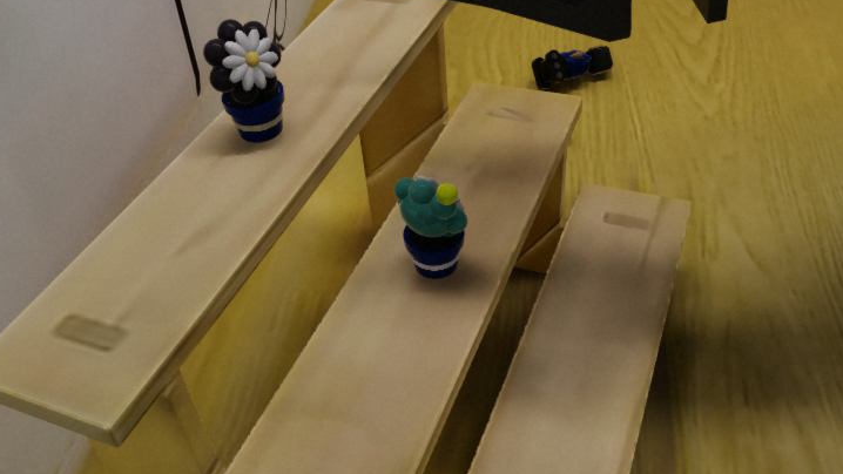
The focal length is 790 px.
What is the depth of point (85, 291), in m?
0.258
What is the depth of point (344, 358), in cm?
30.1
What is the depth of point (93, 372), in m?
0.232
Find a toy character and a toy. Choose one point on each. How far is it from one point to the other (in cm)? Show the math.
Toy character: at (588, 62), depth: about 61.5 cm
Toy: at (440, 214), depth: about 29.8 cm
Gap in the image plane: about 18.7 cm
Depth gap = 61.5 - 29.8 = 31.7 cm
Total distance = sqrt(gap in the image plane^2 + depth gap^2) = sqrt(18.7^2 + 31.7^2) = 36.8 cm
